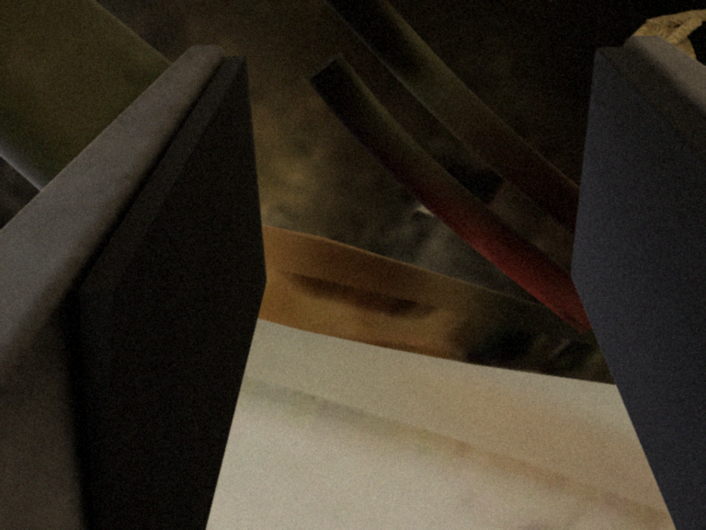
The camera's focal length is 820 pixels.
Query: How far does the camera sit from the red handled pliers seen at <455, 204>, in centimeters? Return JSON.
Result: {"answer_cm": 24.4}
Query: Who is nearer to the camera, the spot at pixel <51, 309> or the spot at pixel <406, 340>? Return JSON.
Result: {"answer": "spot at pixel <51, 309>"}
Query: Depth reading at the spot at pixel <191, 316>, in centimeters? Return JSON.
Result: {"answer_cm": 6.2}
Query: How far off is the spot at pixel <626, 187> from whoever took this picture, in centimeters? Return JSON.
Result: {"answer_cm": 7.7}
Query: Quick one: depth of the spot at pixel <440, 34>, in centimeters? Return JSON.
Result: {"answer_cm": 24.5}
Query: the depth at the spot at pixel <616, 470>, in centimeters? Return JSON.
Result: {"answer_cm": 22.9}
Query: What distance separates the red handled pliers seen at <455, 204> from the spot at pixel <440, 34>, in centimeters? Return JSON.
Result: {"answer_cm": 5.1}
Query: From the spot at pixel <51, 309>, how far is the spot at pixel <406, 340>, in centimeters? Return JSON.
Result: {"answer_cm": 20.5}
